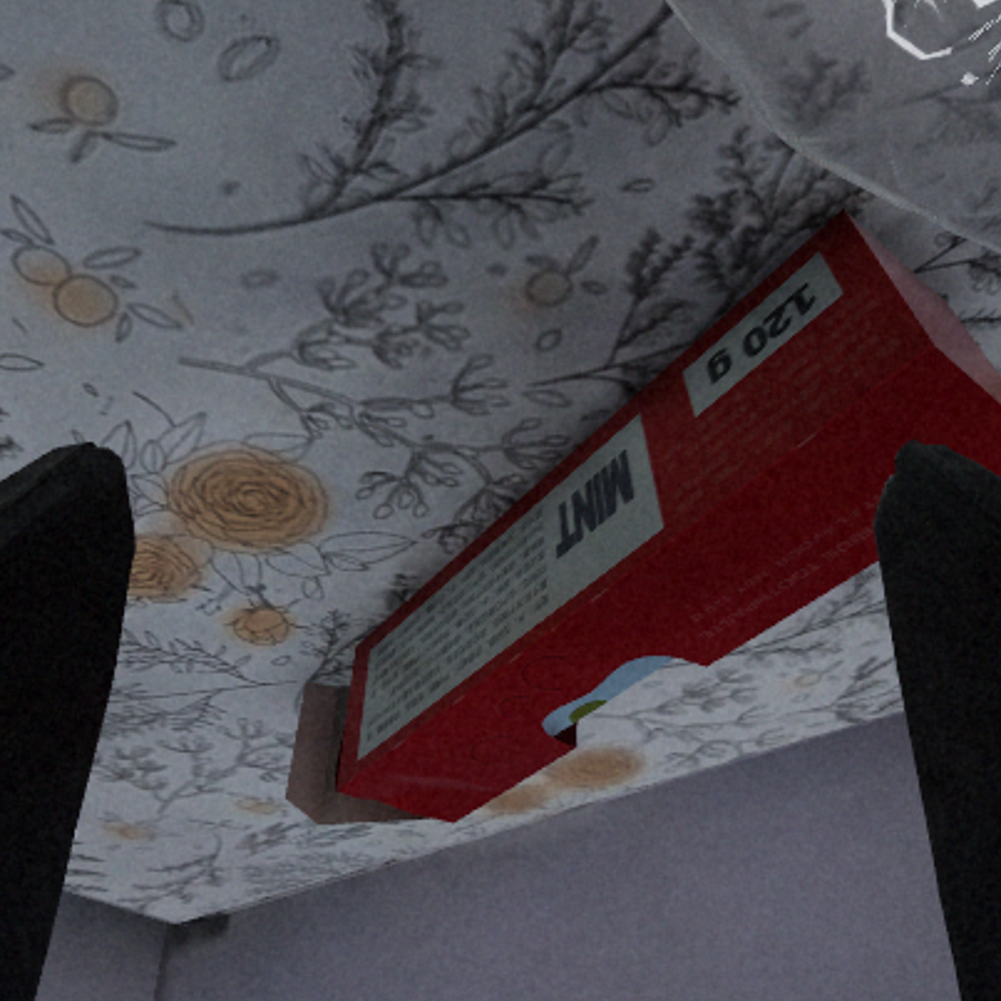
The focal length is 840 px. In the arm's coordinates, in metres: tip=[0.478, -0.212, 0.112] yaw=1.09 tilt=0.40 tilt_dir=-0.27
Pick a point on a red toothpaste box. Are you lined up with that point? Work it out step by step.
Red toothpaste box: at (562, 602)
Spot straight below the gripper: (471, 167)
Error right in the image ≈ 0.015 m
Error up in the image ≈ -0.080 m
Image right, in the arm's axes = (cos(yaw), sin(yaw)) = (cos(1.09), sin(1.09)) = (0.462, 0.887)
Image up, in the arm's axes = (-sin(yaw), cos(yaw)) = (-0.887, 0.462)
Move = error right · image right + error up · image up = 0.015 · (0.462, 0.887) + (-0.080) · (-0.887, 0.462) = (0.078, -0.024) m
Target = tip + move = (0.478, -0.212) + (0.078, -0.024) = (0.556, -0.236) m
Distance to move = √(0.078² + (-0.024)²) = 0.082 m
Lined up (within 0.02 m)? 0.082 ≥ 0.02, so no
